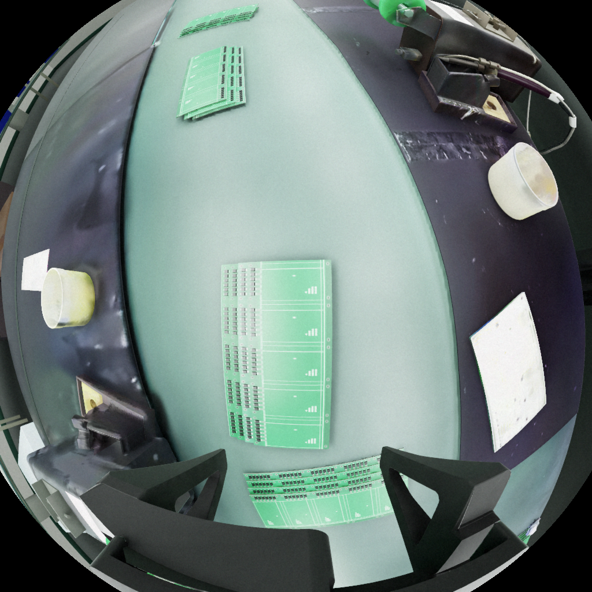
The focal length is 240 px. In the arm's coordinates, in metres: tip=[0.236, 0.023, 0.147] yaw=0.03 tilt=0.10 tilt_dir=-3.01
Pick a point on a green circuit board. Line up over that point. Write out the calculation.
Green circuit board: at (224, 272)
Going straight down, the gripper lands at: (311, 395)
Gap right in the image ~ -0.090 m
Gap up in the image ~ 0.121 m
Image right, in the arm's axes = (cos(yaw), sin(yaw)) = (cos(0.03), sin(0.03)) = (1.000, 0.030)
Image up, in the arm's axes = (-sin(yaw), cos(yaw)) = (-0.030, 1.000)
Move = gap right * image right + gap up * image up = -0.090 * (1.000, 0.030) + 0.121 * (-0.030, 1.000) = (-0.094, 0.118) m
Target = tip + move = (0.236, 0.023) + (-0.094, 0.118) = (0.142, 0.141) m
Distance to move = sqrt((-0.094)**2 + 0.118**2) = 0.151 m
Already lined up (within 0.02 m)? 0.151 >= 0.02, so no
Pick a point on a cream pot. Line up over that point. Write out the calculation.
Cream pot: at (523, 186)
Going straight down, the gripper lands at: (311, 395)
Gap right in the image ~ 0.232 m
Gap up in the image ~ 0.211 m
Image right, in the arm's axes = (cos(yaw), sin(yaw)) = (cos(0.03), sin(0.03)) = (1.000, 0.030)
Image up, in the arm's axes = (-sin(yaw), cos(yaw)) = (-0.030, 1.000)
Move = gap right * image right + gap up * image up = 0.232 * (1.000, 0.030) + 0.211 * (-0.030, 1.000) = (0.226, 0.218) m
Target = tip + move = (0.236, 0.023) + (0.226, 0.218) = (0.462, 0.241) m
Distance to move = sqrt(0.226**2 + 0.218**2) = 0.314 m
Already lined up (within 0.02 m)? 0.314 >= 0.02, so no
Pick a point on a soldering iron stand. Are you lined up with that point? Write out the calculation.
Soldering iron stand: at (124, 429)
Going straight down, the gripper lands at: (311, 395)
Gap right in the image ~ -0.213 m
Gap up in the image ~ -0.060 m
Image right, in the arm's axes = (cos(yaw), sin(yaw)) = (cos(0.03), sin(0.03)) = (1.000, 0.030)
Image up, in the arm's axes = (-sin(yaw), cos(yaw)) = (-0.030, 1.000)
Move = gap right * image right + gap up * image up = -0.213 * (1.000, 0.030) + (-0.060) * (-0.030, 1.000) = (-0.211, -0.066) m
Target = tip + move = (0.236, 0.023) + (-0.211, -0.066) = (0.025, -0.043) m
Distance to move = sqrt((-0.211)**2 + (-0.066)**2) = 0.221 m
Lined up (within 0.02 m)? 0.221 >= 0.02, so no
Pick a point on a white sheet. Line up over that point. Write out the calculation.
White sheet: at (508, 401)
Going straight down, the gripper lands at: (311, 395)
Gap right in the image ~ 0.252 m
Gap up in the image ~ -0.037 m
Image right, in the arm's axes = (cos(yaw), sin(yaw)) = (cos(0.03), sin(0.03)) = (1.000, 0.030)
Image up, in the arm's axes = (-sin(yaw), cos(yaw)) = (-0.030, 1.000)
Move = gap right * image right + gap up * image up = 0.252 * (1.000, 0.030) + (-0.037) * (-0.030, 1.000) = (0.253, -0.029) m
Target = tip + move = (0.236, 0.023) + (0.253, -0.029) = (0.489, -0.006) m
Distance to move = sqrt(0.253**2 + (-0.029)**2) = 0.255 m
Already lined up (within 0.02 m)? 0.255 >= 0.02, so no
